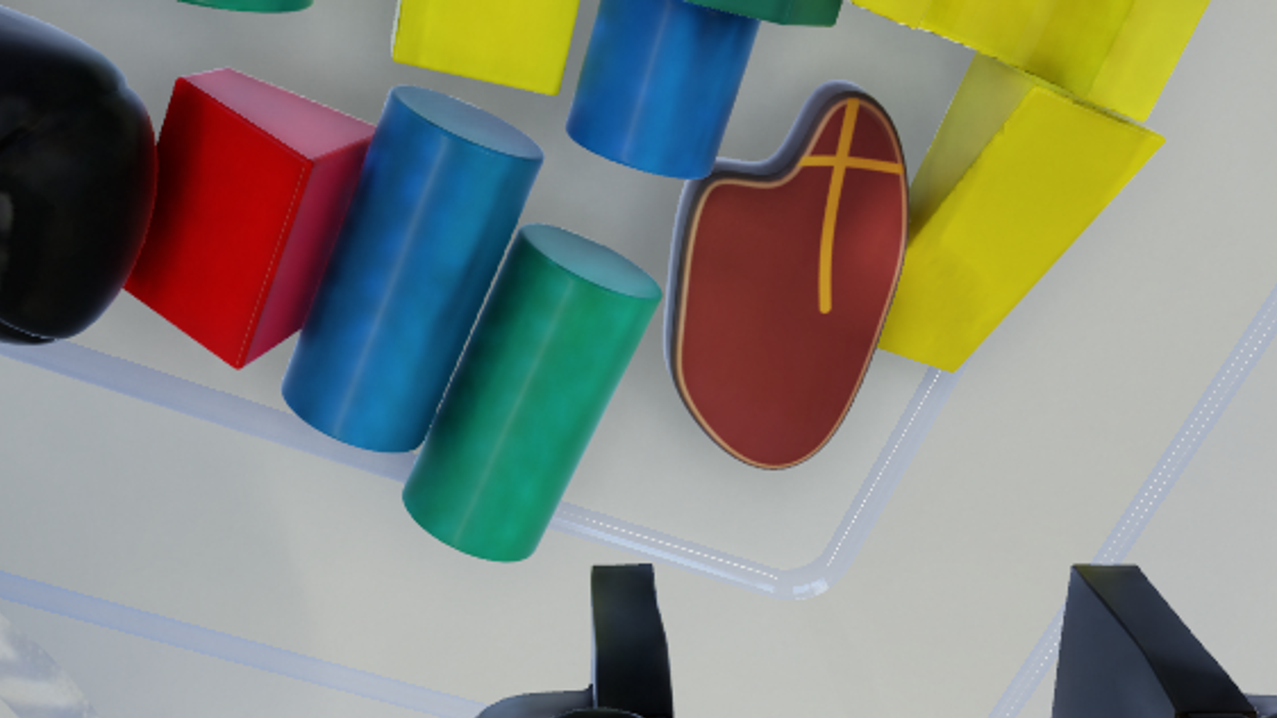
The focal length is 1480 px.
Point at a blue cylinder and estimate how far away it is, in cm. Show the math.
Location: (401, 219)
Edges: (341, 440), (474, 107)
Span in pixels = sqrt((474 - 341)^2 + (440 - 107)^2) = 359 px
True span ≈ 6.4 cm
Depth = focal length * true span / span in pixels = 1480 * 6.4 / 359 = 26.4 cm
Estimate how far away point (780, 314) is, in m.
0.287
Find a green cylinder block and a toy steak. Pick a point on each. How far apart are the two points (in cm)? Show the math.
Green cylinder block: pixel (564, 303), depth ≈ 26.4 cm
Toy steak: pixel (835, 187), depth ≈ 27.6 cm
Difference across the image ≈ 5.5 cm
Depth difference = 27.6 - 26.4 = 1.2 cm
Straight-line distance = sqrt(difference across the image^2 + depth difference^2) = sqrt(5.5^2 + 1.2^2) = 5.6 cm
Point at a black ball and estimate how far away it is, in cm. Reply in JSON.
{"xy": [39, 135], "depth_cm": 21.8}
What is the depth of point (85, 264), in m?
0.233
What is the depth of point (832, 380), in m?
0.296
